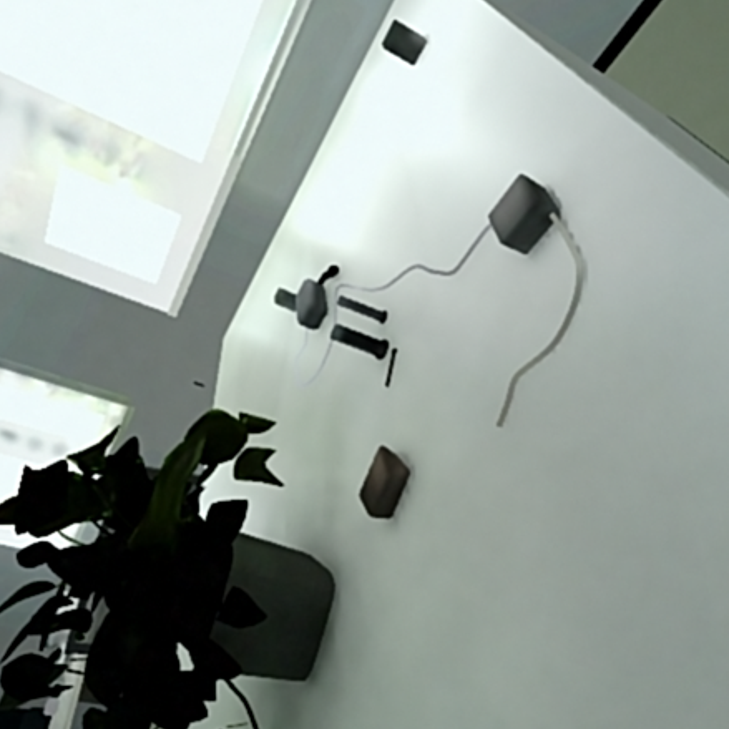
Say how far point [513, 474] is from the small dark brown block near [386, 494].

157 mm

Now find how far the potted plant near [234, 601] is from point [341, 563].

168 mm

In the actual world, point [430, 663] is how far from point [499, 225]?

377 mm

